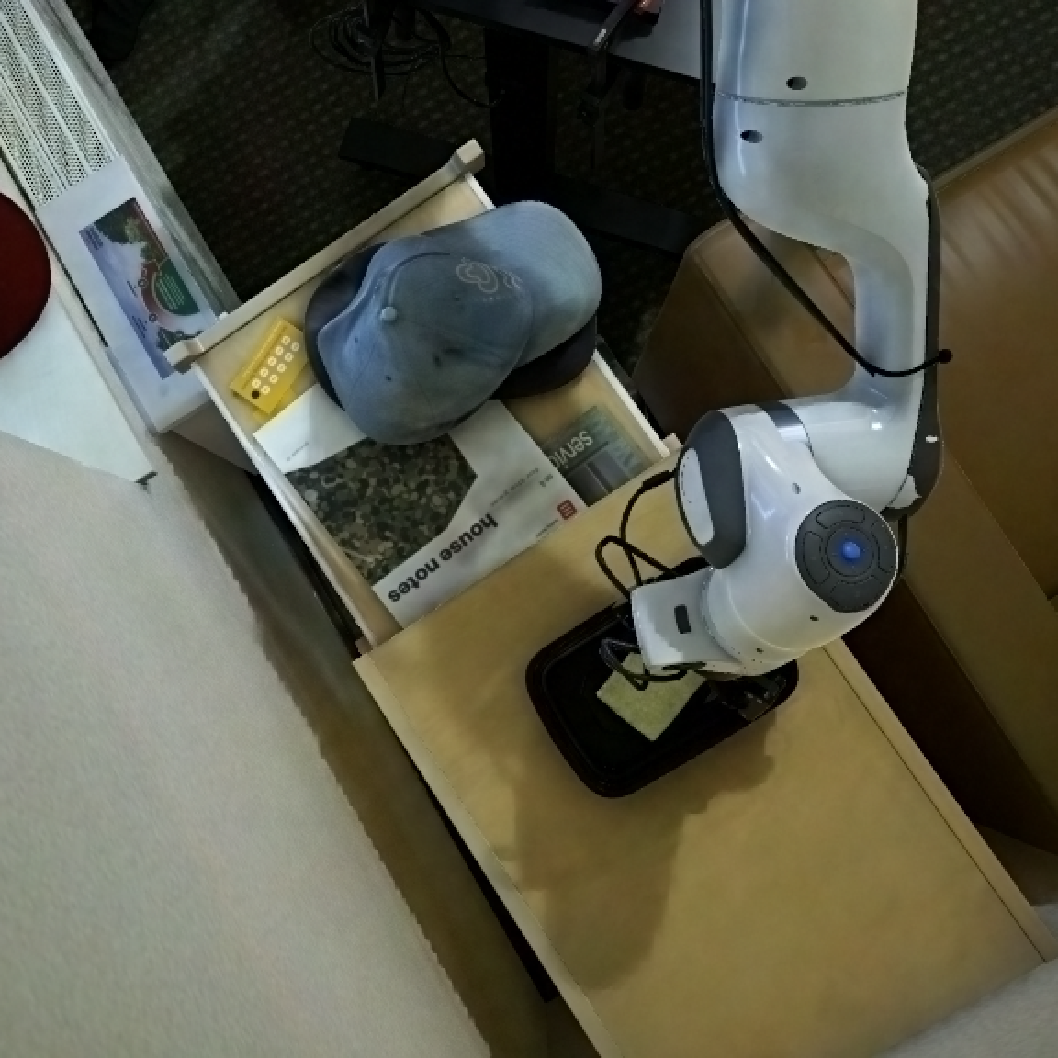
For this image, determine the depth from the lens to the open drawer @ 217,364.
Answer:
118.5 cm.
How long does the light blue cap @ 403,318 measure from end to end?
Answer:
28.7 cm.
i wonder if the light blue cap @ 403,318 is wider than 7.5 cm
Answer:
Yep.
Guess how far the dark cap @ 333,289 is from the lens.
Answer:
115.3 cm.
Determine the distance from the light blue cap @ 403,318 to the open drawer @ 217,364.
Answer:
24.6 cm.
